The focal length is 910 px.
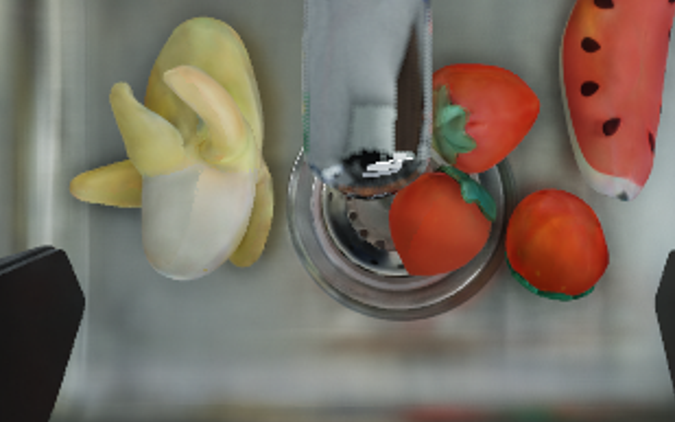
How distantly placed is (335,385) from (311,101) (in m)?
0.318

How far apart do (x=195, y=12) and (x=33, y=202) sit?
0.414ft

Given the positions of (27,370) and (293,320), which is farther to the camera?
(293,320)

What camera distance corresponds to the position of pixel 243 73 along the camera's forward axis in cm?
43.8

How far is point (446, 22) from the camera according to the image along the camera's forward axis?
462 millimetres

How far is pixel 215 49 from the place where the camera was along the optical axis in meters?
0.431

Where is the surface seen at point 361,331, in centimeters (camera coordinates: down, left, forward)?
(6.1, -1.3, 47.6)

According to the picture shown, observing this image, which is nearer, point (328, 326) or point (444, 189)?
point (444, 189)

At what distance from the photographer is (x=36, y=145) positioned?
474 mm

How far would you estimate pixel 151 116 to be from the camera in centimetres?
41.5

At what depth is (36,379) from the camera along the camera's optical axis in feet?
0.356

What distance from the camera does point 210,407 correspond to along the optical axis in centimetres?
47.2

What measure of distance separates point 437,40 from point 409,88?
0.301 m

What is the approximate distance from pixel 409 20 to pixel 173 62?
278mm

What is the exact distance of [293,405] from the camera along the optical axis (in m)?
0.469

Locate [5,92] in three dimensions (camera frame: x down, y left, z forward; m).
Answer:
(-0.059, 0.163, 0.460)

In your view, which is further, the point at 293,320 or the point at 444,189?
the point at 293,320
